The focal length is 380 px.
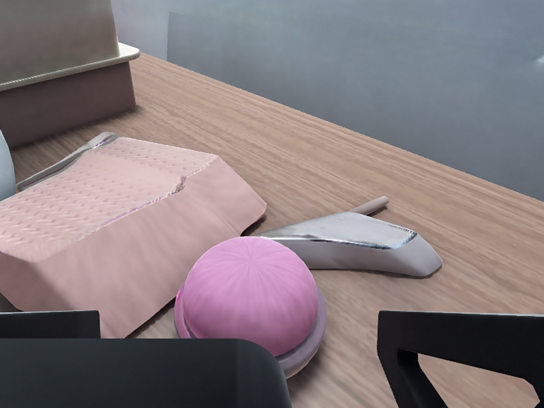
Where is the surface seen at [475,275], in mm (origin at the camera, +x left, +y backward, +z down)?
(-111, -220, 39)

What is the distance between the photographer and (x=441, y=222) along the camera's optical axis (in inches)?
10.13

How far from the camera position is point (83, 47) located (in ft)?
1.01

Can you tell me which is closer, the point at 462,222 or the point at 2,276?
the point at 2,276

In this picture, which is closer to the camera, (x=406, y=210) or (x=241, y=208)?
(x=241, y=208)

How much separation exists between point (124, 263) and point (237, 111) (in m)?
0.25

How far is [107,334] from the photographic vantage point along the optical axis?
16.4cm

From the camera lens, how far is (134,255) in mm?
184

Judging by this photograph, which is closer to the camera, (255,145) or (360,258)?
(360,258)

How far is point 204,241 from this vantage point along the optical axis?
20.7 cm

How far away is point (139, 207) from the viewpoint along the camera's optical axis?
7.73 inches

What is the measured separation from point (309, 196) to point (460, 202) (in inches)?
4.08

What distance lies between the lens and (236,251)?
0.523 feet

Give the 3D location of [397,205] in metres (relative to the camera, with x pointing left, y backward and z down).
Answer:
(-0.085, -0.271, 0.001)

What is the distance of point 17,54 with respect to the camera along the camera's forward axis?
0.27m

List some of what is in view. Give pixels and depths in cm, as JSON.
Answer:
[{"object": "thin rod", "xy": [366, 209], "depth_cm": 25.4}, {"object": "white packet", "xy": [349, 232], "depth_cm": 21.7}]

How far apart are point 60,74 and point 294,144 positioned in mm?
206

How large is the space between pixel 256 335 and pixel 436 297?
11.1 centimetres
